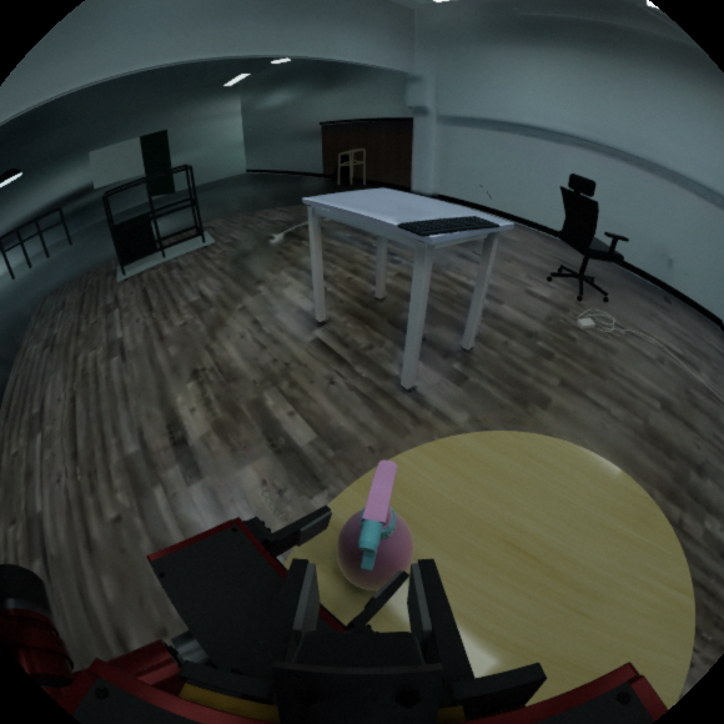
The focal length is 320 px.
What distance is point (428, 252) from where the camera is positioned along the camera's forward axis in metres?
1.04

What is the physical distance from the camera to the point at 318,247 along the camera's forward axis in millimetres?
1628

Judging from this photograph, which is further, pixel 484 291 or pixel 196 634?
pixel 484 291

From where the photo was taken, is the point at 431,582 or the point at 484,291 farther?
the point at 484,291

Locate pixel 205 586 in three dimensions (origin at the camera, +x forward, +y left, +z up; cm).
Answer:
(15.4, 10.4, -14.7)

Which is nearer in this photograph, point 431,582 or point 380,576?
point 431,582

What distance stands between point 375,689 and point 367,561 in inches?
7.29

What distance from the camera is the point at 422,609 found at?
8.4 centimetres

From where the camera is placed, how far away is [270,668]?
57 millimetres

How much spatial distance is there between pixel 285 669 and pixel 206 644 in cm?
16.7

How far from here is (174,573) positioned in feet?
0.50

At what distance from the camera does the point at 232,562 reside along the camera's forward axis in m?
0.18

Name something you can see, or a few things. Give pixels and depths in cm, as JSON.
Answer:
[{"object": "white table", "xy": [358, 207], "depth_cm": 128.7}, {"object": "black keyboard", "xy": [420, 226], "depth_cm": 101.4}]

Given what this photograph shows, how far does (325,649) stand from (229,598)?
0.558ft

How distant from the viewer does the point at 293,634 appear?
7.5 centimetres

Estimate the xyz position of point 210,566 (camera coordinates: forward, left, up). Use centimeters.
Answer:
(16.9, 10.5, -14.0)

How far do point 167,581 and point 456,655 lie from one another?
186 mm

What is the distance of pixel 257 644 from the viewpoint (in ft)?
0.42
